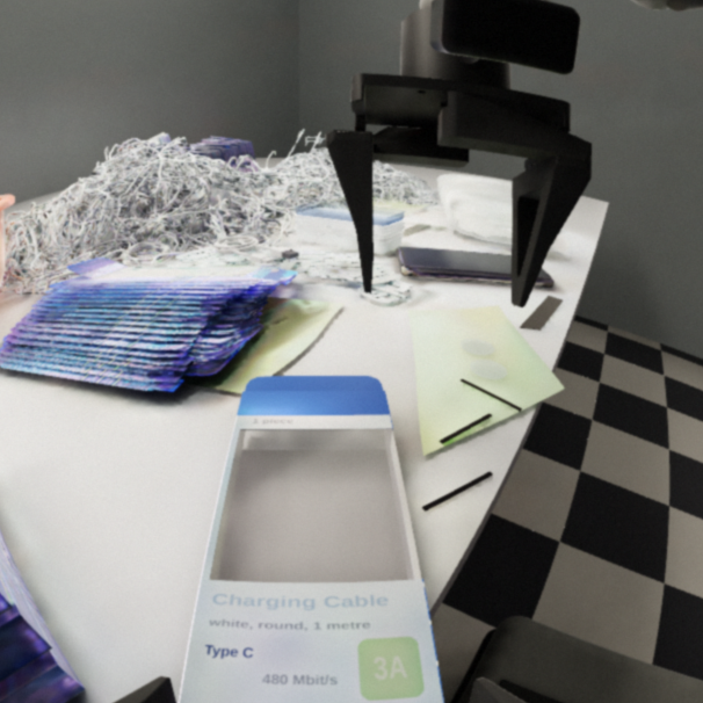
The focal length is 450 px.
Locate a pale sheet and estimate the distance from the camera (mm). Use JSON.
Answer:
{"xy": [443, 419], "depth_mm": 233}

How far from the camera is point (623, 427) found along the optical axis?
1.360 metres

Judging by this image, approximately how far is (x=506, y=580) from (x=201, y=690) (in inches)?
37.52

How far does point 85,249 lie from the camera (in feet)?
1.582

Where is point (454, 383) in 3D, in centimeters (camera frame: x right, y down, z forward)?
(6.2, 1.9, 26.5)

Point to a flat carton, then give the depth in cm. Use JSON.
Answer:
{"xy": [100, 273], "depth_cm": 36.3}

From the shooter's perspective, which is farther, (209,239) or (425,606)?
(209,239)

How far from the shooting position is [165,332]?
27.4 centimetres

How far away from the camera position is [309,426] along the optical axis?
7.59 inches

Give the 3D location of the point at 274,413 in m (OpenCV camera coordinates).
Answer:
(-0.035, 0.028, 0.200)

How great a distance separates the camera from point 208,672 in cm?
9.4

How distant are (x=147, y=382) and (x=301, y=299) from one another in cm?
16.3

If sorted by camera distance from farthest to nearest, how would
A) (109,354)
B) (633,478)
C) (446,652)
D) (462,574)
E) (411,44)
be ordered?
(633,478), (462,574), (446,652), (109,354), (411,44)

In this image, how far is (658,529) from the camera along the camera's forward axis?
3.138ft

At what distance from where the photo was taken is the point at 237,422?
0.632ft

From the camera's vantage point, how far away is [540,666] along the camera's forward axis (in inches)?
19.96

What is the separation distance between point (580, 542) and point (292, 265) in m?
0.978

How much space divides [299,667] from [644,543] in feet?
3.945

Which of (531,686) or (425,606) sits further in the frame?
(531,686)
